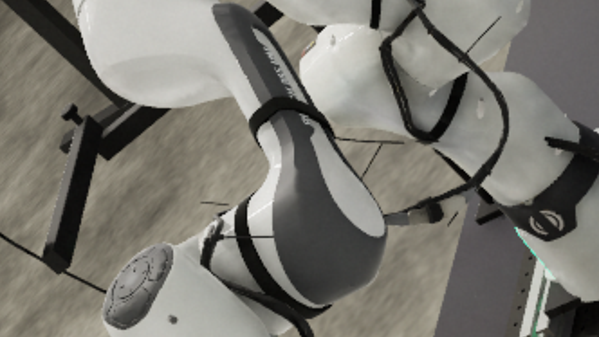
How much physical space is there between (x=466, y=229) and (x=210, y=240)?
3.567 feet

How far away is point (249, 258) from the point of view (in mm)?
1352

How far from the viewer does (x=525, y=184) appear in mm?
1918

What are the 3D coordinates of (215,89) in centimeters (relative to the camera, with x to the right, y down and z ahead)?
(-6.3, -6.0, 147.1)

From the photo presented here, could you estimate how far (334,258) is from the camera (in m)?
1.335

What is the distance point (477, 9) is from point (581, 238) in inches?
11.40

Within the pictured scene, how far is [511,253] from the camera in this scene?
228.2 centimetres

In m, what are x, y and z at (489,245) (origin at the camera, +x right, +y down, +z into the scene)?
(0.229, 0.093, 2.329)

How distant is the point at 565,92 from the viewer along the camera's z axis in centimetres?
245.7

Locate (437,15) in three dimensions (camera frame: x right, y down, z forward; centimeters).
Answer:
(12.8, -14.2, 180.1)

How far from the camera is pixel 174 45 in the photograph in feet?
4.778

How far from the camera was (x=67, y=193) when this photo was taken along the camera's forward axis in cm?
217.7

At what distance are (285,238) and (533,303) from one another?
2.576ft

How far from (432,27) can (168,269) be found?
1.578 feet

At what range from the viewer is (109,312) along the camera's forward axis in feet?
4.331

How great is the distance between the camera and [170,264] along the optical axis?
1.307m
